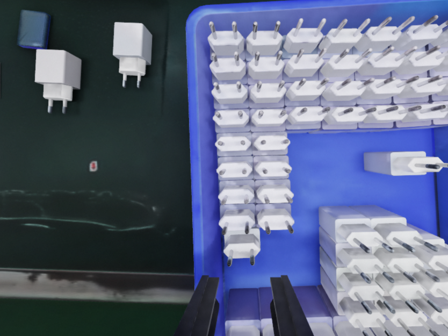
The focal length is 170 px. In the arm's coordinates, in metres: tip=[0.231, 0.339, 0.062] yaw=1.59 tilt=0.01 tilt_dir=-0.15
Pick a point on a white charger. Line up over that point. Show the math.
White charger: at (375, 91)
Where the gripper would land: (245, 255)
Offset right in the image ≈ 0.123 m
Offset up in the image ≈ 0.155 m
Image right, in the arm's axes = (cos(yaw), sin(yaw)) = (cos(1.59), sin(1.59)) = (-0.019, 1.000)
Image up, in the arm's axes = (-sin(yaw), cos(yaw)) = (-1.000, -0.019)
Move = offset right · image right + offset up · image up = 0.123 · (-0.019, 1.000) + 0.155 · (-1.000, -0.019) = (-0.157, 0.120) m
New position = tip + move = (0.231, 0.339) + (-0.157, 0.120) = (0.074, 0.459) m
Length of the move = √((-0.157)² + 0.120²) = 0.198 m
Already lined up (within 0.02 m)? 0.198 ≥ 0.02, so no
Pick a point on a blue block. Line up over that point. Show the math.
Blue block: at (39, 26)
Where the gripper would land: (245, 255)
Offset right in the image ≈ -0.286 m
Offset up in the image ≈ 0.270 m
Image right, in the arm's axes = (cos(yaw), sin(yaw)) = (cos(1.59), sin(1.59)) = (-0.019, 1.000)
Image up, in the arm's axes = (-sin(yaw), cos(yaw)) = (-1.000, -0.019)
Move = offset right · image right + offset up · image up = -0.286 · (-0.019, 1.000) + 0.270 · (-1.000, -0.019) = (-0.265, -0.291) m
New position = tip + move = (0.231, 0.339) + (-0.265, -0.291) = (-0.034, 0.048) m
Length of the move = √((-0.265)² + (-0.291)²) = 0.394 m
Already lined up (within 0.02 m)? 0.394 ≥ 0.02, so no
